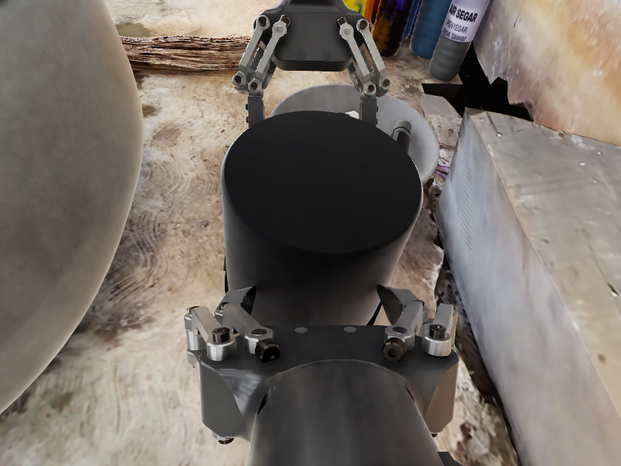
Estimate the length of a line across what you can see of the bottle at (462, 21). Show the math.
True size ≈ 6.0 cm
Edges: (446, 15), (477, 28)
Size in the image = √((477 - 446)² + (28 - 15)²) = 34 px
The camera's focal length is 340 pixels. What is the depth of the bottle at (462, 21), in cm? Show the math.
Distance = focal length · true size / size in the image = 340 · 6.0 / 34 = 60.0 cm
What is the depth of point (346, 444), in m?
0.064
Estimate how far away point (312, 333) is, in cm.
13.7
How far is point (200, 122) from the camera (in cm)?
52.5
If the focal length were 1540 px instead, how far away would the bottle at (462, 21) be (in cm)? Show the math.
Distance = focal length · true size / size in the image = 1540 · 6.0 / 34 = 271.8 cm
